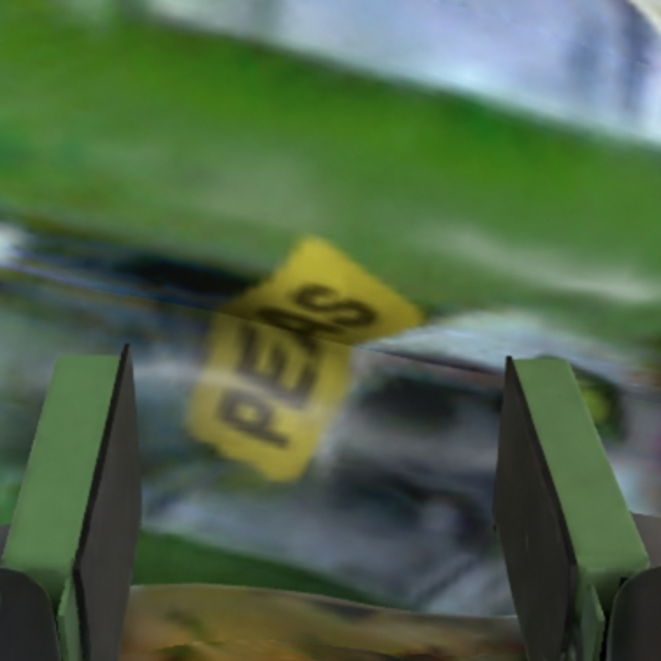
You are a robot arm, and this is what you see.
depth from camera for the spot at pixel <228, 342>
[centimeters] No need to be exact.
Roughly 14 cm

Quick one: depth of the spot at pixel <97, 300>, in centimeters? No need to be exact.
Roughly 14 cm

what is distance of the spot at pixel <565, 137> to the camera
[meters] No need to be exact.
Roughly 0.13 m

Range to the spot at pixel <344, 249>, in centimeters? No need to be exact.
Roughly 13 cm

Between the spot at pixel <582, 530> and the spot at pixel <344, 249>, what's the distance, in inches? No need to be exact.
Roughly 2 in

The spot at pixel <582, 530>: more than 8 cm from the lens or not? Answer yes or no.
Yes

